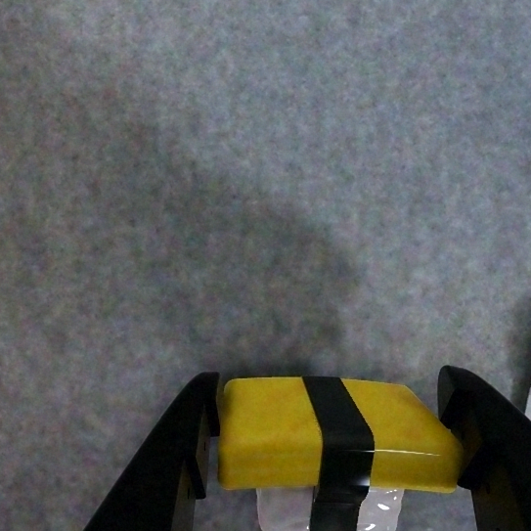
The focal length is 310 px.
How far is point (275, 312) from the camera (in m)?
0.086
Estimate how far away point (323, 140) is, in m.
0.086
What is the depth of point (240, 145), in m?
0.086
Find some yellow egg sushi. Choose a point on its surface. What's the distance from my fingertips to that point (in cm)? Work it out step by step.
Where the fingertips would meet: pixel (297, 372), depth: about 6.7 cm
Yellow egg sushi: pixel (291, 436), depth: about 5.1 cm
Ahead = object depth - fingertip depth = 5.1 - 6.7 = -1.6 cm
Right of the fingertips: about -0.3 cm
Down from the fingertips: about 0.6 cm
Straight-line distance = sqrt(ahead^2 + right^2 + down^2) = sqrt((-1.6)^2 + (-0.3)^2 + 0.6^2) = 1.7 cm
